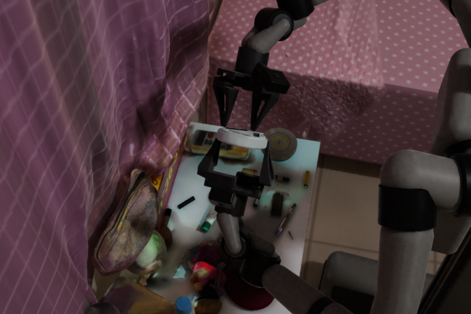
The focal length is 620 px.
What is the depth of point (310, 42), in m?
1.998
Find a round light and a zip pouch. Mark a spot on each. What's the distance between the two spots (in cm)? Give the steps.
Round light: at (260, 139), depth: about 108.8 cm
Zip pouch: at (119, 249), depth: about 115.9 cm
Offset across the image: about 33.7 cm
Depth offset = 115.9 - 108.8 = 7.1 cm
Distance = sqrt(offset across the image^2 + depth offset^2) = sqrt(33.7^2 + 7.1^2) = 34.4 cm
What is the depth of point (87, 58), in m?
0.942
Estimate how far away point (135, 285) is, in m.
1.246
